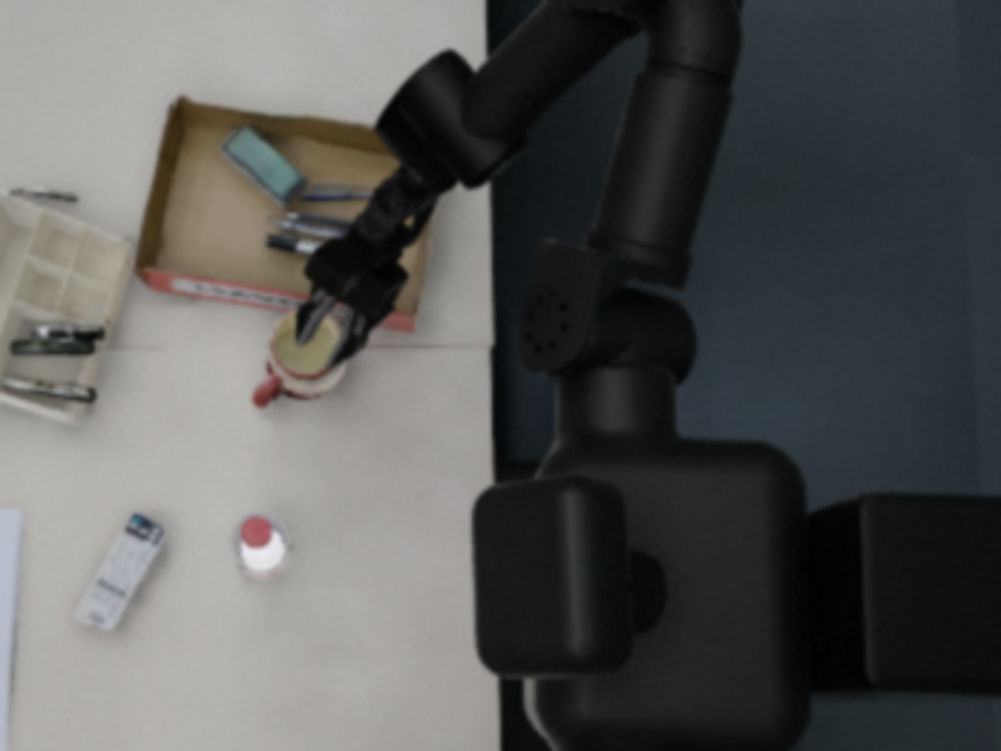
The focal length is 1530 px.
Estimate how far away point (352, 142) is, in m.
1.859
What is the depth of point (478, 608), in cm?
116.4
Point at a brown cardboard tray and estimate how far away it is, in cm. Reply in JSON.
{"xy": [197, 220], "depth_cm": 186.4}
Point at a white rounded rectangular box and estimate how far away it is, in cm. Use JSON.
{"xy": [99, 605], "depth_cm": 175.7}
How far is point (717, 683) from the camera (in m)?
1.191
